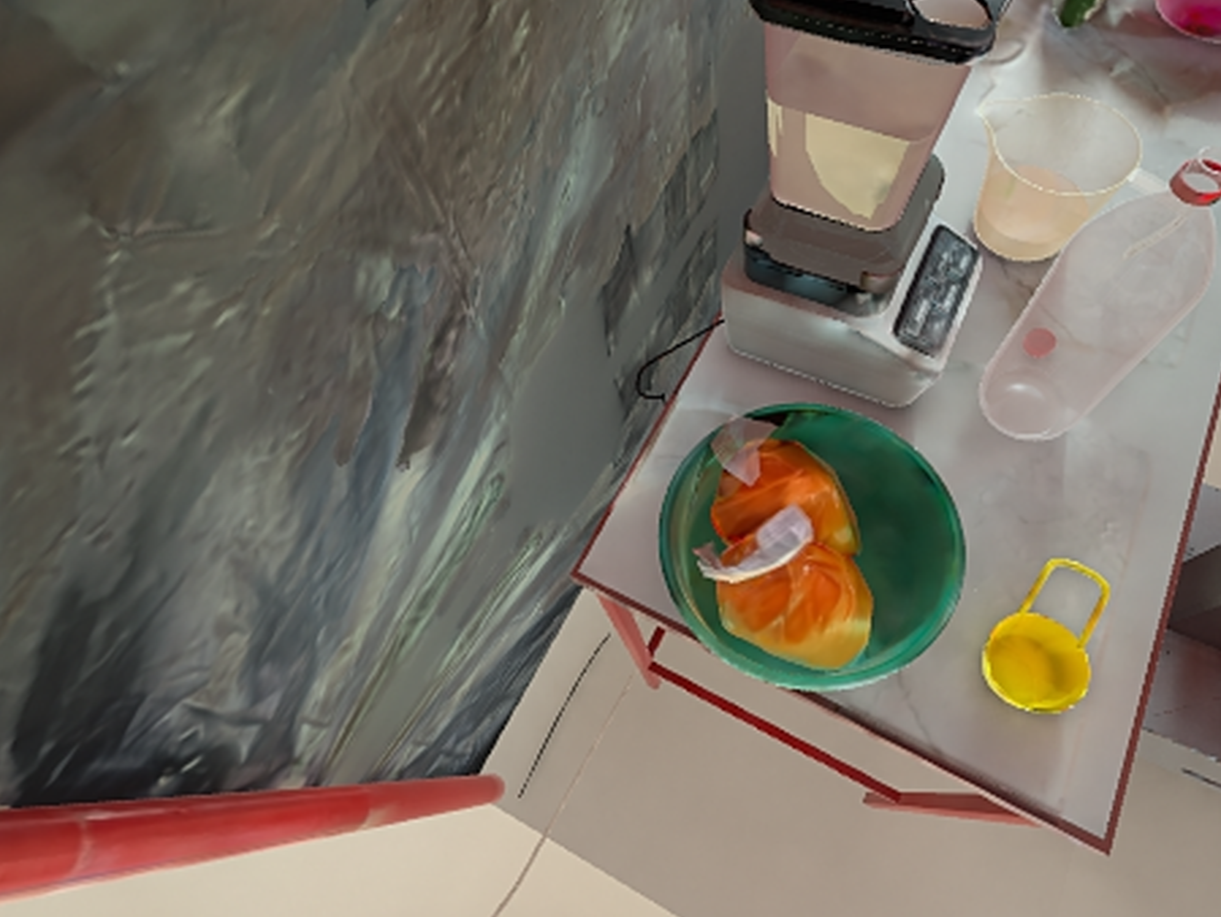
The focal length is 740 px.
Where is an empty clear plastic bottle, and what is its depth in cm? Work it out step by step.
Location: (1146, 261)
Opposite edges: (1067, 241), (1163, 337)
Span in the image = sqrt((1163 - 1067)^2 + (337 - 241)^2) = 136 px
Real span: about 10.5 cm
Distance from the camera = focal length * real span / span in the image = 740 * 10.5 / 136 = 57.1 cm
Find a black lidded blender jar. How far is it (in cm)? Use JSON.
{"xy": [834, 115], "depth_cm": 54.1}
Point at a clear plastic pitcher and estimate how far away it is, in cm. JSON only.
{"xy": [1035, 207], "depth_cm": 77.1}
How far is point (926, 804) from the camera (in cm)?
105.2
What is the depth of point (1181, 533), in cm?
71.4
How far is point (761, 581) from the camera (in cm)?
66.8
